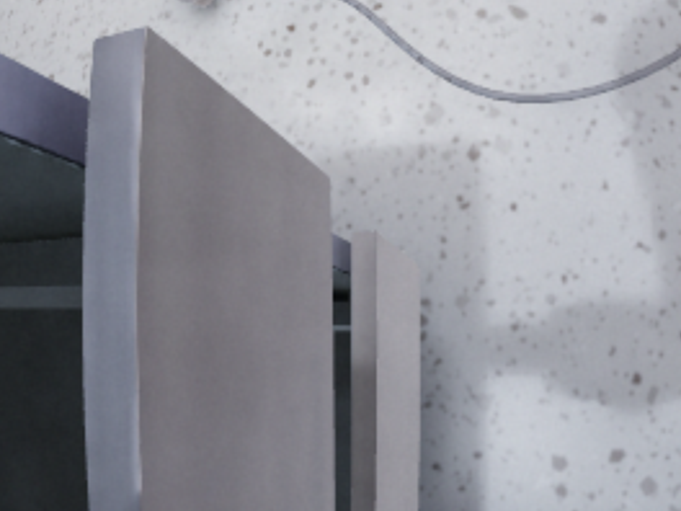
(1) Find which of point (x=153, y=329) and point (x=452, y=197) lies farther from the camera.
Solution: Point (x=452, y=197) is the farther one.
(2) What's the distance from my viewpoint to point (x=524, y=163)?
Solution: Estimated at 61.3 cm.
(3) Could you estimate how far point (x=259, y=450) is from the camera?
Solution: Roughly 19.0 cm from the viewpoint.
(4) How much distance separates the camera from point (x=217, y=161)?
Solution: The depth is 17.2 cm.
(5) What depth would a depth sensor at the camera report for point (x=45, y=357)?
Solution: About 33.1 cm.
